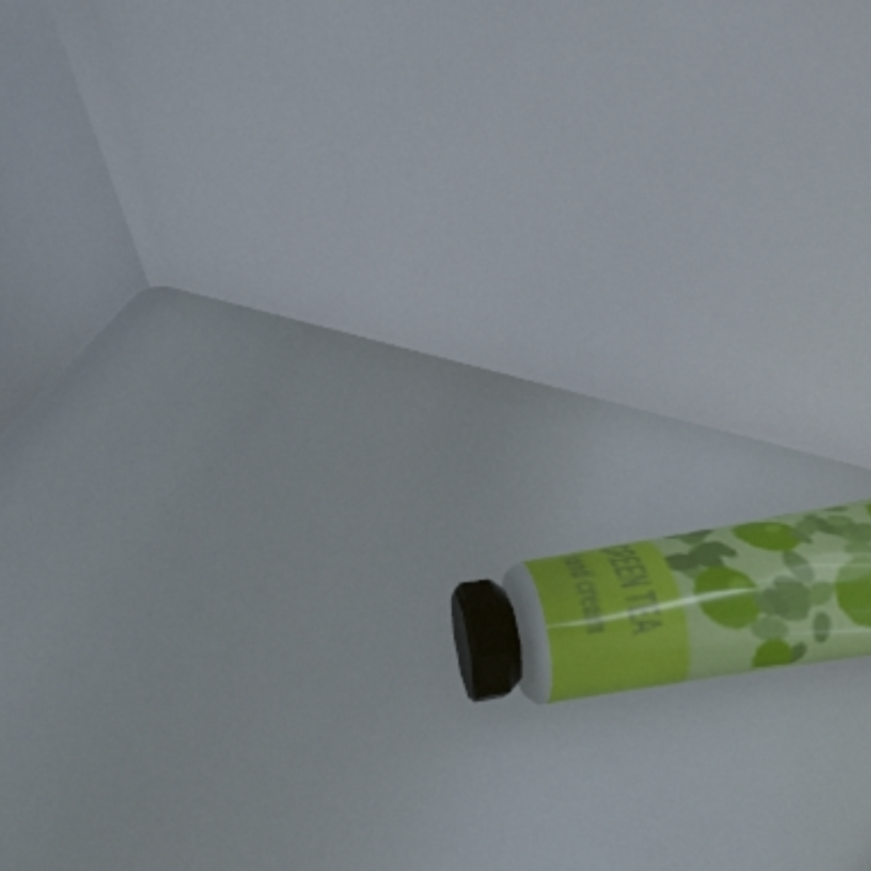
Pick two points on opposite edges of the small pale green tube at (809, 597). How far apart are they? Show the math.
True size ≈ 2.8 cm
Edge pixels: (797, 511), (818, 661)
Size in the image = √((818 - 797)² + (661 - 511)²) = 151 px
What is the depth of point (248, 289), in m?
0.218
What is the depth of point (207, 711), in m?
0.154
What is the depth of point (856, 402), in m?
0.180
